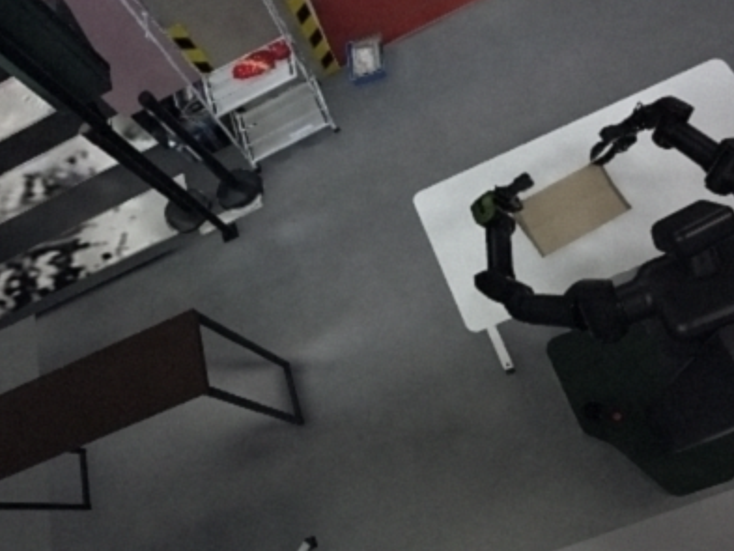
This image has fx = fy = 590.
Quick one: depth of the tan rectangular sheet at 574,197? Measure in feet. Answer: 6.8 ft
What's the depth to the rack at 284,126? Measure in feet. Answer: 11.6 ft
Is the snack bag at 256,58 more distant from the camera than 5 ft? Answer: Yes
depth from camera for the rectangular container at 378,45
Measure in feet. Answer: 11.6 ft
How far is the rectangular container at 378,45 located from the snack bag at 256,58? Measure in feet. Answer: 2.5 ft
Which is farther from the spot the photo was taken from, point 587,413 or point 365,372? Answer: Point 365,372
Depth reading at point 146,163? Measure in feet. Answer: 9.0 ft
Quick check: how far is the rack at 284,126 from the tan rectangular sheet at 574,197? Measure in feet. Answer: 6.6 ft
